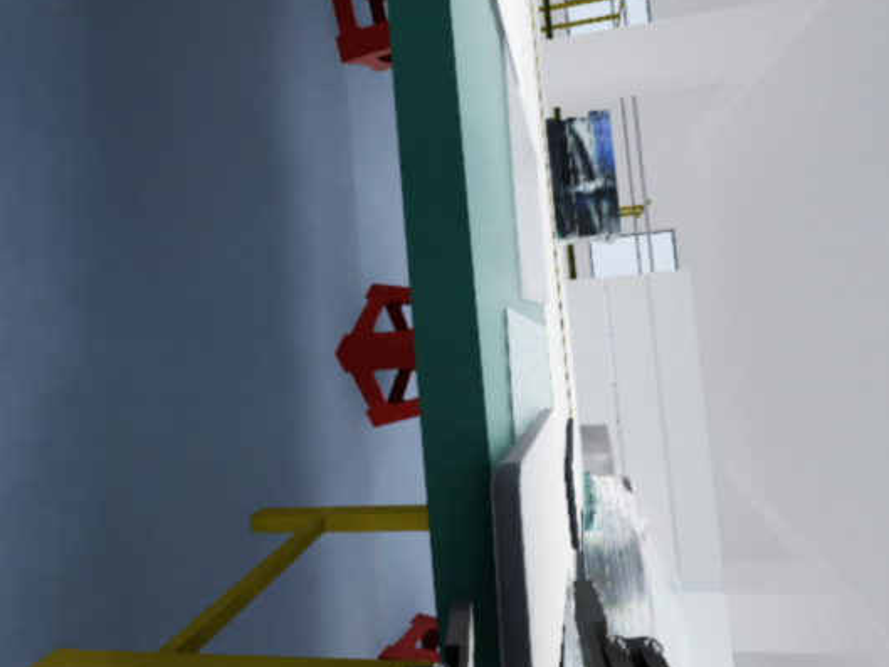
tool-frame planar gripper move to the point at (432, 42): left: 37 mm / up: 224 mm
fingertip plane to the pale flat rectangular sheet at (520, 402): 102 mm
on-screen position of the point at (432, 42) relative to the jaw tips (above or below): above
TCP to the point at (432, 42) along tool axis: 42 mm
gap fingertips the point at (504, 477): 48 mm
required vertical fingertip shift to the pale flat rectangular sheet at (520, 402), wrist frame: up: 45 mm
